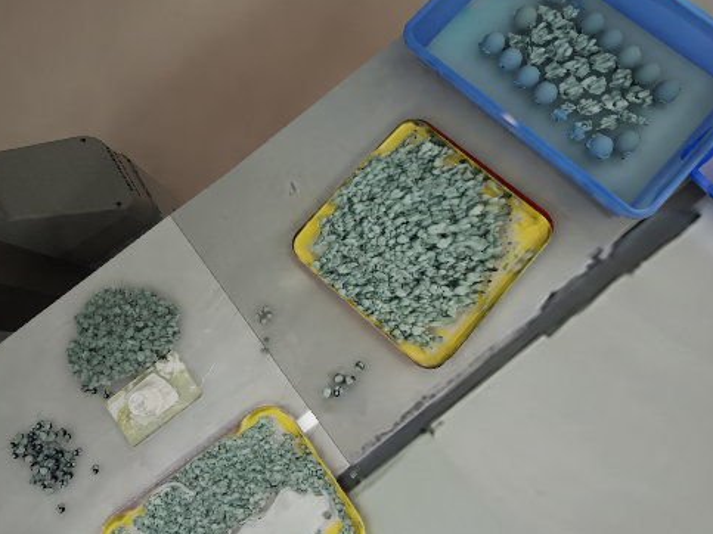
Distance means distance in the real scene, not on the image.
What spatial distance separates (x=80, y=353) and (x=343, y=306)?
1.107 feet

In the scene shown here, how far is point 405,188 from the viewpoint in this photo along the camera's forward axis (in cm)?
63.7

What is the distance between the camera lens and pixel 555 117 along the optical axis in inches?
24.98

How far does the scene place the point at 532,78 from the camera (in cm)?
64.0

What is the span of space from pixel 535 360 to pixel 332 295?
0.26m

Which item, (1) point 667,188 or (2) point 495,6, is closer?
(1) point 667,188

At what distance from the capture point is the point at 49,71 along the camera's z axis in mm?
1604

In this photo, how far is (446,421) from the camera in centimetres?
59.8

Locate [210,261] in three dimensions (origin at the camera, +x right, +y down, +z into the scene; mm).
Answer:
(-191, -7, 657)

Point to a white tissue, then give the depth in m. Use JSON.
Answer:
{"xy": [290, 530], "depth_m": 0.573}

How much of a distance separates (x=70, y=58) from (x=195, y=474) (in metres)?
1.54

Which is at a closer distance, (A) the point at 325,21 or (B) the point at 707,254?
(B) the point at 707,254

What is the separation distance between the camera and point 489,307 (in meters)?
0.60

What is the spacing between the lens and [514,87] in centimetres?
66.6

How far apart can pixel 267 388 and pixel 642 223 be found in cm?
51.1

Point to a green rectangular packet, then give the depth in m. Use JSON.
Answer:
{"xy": [135, 430], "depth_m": 0.619}

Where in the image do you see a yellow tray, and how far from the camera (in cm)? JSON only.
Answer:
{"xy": [284, 425], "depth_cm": 60.8}

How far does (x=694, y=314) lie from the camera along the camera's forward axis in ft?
1.96

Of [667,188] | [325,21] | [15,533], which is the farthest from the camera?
[325,21]

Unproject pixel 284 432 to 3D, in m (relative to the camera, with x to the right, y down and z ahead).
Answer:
(-0.087, 0.200, 0.604)
